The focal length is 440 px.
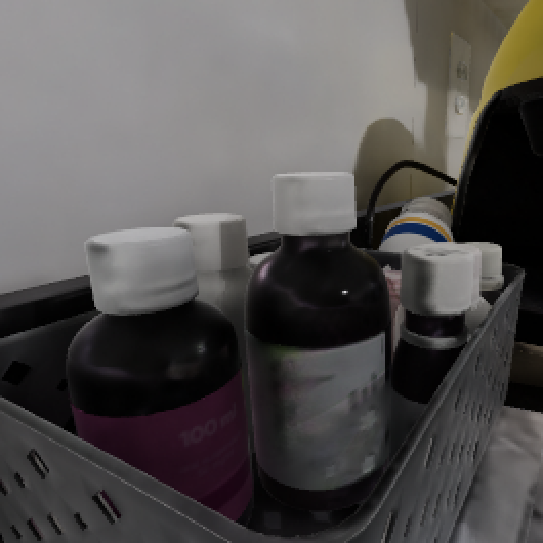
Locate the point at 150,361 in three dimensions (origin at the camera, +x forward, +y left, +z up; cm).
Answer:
(12.4, 2.7, -2.4)

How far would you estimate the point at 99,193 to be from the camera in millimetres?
210

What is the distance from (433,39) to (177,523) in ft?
1.716

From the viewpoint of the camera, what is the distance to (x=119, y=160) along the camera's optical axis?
21.5 cm

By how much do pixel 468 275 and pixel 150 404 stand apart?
0.102m

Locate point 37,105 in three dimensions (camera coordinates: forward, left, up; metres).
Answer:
(0.189, 0.080, 0.062)

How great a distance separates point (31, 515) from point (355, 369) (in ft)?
0.311

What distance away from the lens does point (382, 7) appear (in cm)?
36.6

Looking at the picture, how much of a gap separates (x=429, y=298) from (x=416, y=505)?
6.3cm

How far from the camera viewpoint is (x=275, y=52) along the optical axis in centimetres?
27.8

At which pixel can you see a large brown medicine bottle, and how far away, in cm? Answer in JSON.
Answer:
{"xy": [304, 455], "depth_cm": 14.8}

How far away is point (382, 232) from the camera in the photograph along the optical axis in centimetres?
38.0

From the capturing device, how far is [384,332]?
0.144 m

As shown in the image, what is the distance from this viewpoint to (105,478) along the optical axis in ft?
0.310

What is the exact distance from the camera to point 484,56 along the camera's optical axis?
0.608 metres
